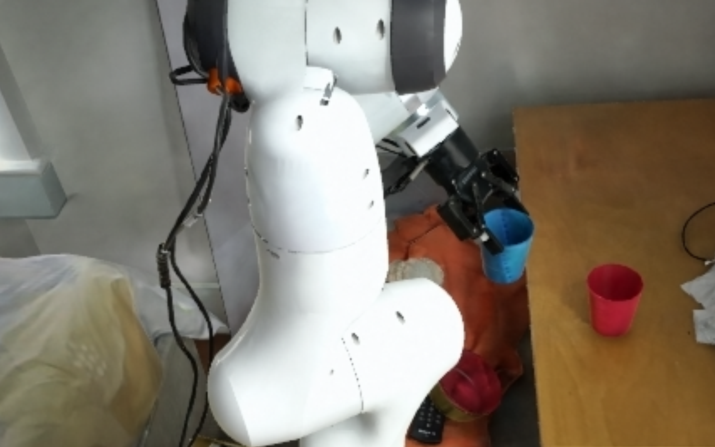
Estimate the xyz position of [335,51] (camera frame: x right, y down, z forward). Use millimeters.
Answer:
(-16, -128, 665)

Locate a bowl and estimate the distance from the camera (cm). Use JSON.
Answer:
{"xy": [439, 400], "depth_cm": 143.3}

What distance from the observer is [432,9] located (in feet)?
2.137

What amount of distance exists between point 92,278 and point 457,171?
31.02 inches

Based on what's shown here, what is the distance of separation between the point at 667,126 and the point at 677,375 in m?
0.604

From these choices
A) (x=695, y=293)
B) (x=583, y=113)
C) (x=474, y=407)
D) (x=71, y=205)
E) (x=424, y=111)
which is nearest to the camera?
(x=424, y=111)

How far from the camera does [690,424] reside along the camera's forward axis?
3.819 feet

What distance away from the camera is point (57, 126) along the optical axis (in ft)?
6.699

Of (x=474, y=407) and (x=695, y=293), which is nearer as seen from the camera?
(x=695, y=293)

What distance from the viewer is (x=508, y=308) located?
5.423 feet

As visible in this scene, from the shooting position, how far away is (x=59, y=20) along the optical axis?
1856 millimetres

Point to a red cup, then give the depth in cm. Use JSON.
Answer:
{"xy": [610, 285], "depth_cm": 130.6}

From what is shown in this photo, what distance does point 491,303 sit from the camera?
1659mm

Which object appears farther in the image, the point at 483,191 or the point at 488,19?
the point at 488,19

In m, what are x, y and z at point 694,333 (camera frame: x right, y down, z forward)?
(0.482, 0.158, 1.280)

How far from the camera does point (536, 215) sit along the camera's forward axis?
1514 millimetres

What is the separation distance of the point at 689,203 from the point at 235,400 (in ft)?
3.238

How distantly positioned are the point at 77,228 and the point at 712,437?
1627 millimetres

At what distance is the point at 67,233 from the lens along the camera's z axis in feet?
7.444
